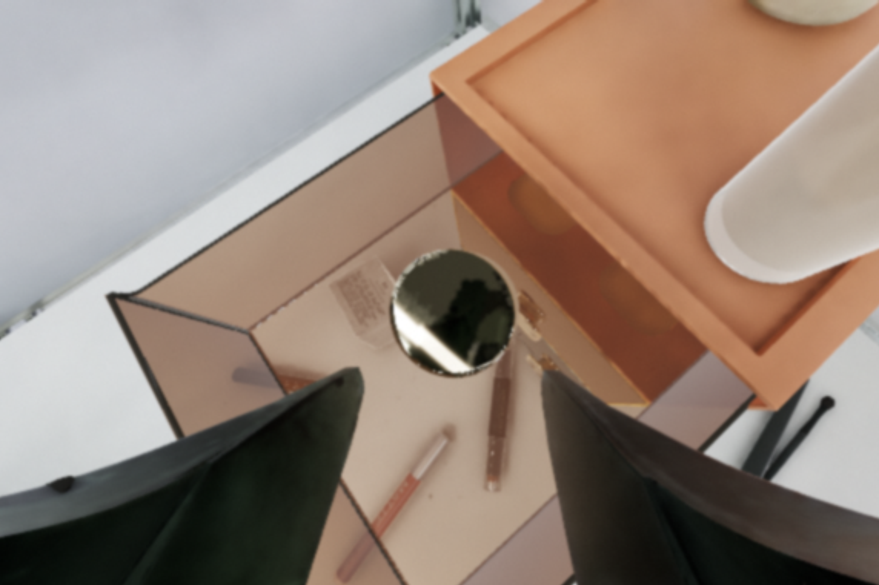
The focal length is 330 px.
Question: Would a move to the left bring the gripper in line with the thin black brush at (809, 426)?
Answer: Nope

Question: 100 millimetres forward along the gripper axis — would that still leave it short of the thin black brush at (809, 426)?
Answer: Nope

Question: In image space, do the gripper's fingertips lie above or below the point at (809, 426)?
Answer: Above

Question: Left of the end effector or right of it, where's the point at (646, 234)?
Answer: right

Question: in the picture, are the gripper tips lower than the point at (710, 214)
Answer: Yep

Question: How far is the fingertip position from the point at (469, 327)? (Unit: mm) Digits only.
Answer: 29

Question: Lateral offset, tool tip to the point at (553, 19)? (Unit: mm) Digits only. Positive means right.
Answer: 40

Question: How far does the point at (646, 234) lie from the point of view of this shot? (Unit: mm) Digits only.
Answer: 110

